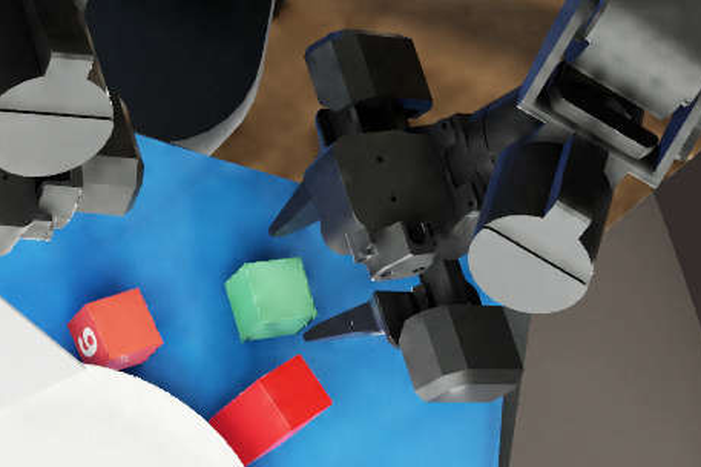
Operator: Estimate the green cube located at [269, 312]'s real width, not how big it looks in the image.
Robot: 0.04 m
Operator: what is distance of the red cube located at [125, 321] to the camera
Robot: 2.18 m
